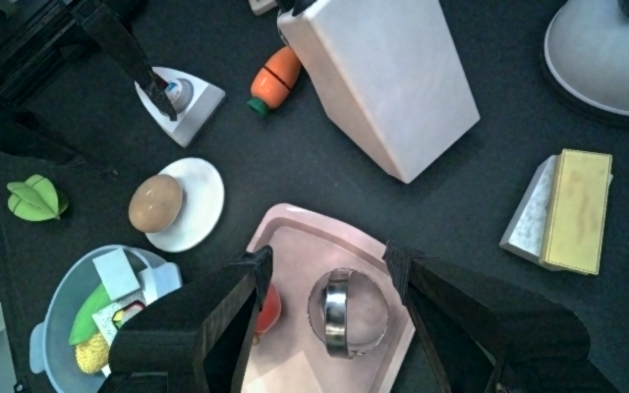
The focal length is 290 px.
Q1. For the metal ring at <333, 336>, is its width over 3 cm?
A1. Yep.

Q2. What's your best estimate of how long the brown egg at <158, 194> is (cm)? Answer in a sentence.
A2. In real life, the brown egg at <158, 194> is about 5.9 cm long.

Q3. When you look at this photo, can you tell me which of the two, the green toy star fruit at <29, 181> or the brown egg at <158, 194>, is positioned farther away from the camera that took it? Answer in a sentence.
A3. Between the brown egg at <158, 194> and the green toy star fruit at <29, 181>, the one that lies farther from the camera is the green toy star fruit.

